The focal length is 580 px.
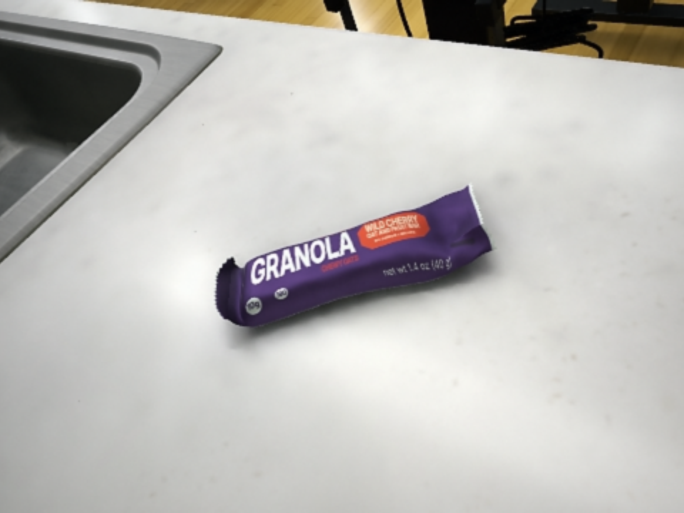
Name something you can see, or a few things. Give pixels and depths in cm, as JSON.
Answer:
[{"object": "purple snack bar", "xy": [277, 291], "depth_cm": 29.0}]

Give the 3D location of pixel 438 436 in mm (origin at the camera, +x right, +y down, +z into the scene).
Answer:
(40, 75, 239)

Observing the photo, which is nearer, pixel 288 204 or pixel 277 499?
pixel 277 499

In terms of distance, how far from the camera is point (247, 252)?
1.114ft

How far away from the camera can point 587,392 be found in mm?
231

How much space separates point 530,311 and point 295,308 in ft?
0.375

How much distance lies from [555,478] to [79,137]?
66.6 centimetres

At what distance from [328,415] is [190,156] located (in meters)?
0.234

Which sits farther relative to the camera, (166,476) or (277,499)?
(166,476)

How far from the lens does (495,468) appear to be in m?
0.224

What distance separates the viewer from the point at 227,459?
26.2 centimetres

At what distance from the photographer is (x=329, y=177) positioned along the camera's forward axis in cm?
36.0

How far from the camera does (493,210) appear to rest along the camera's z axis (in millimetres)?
305

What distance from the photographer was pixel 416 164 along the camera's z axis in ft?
1.130

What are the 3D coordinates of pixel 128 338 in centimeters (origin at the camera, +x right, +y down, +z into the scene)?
(-11.5, 4.5, 32.5)

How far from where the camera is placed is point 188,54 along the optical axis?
502 millimetres

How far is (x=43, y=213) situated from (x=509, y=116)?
321mm

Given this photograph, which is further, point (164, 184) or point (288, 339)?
point (164, 184)
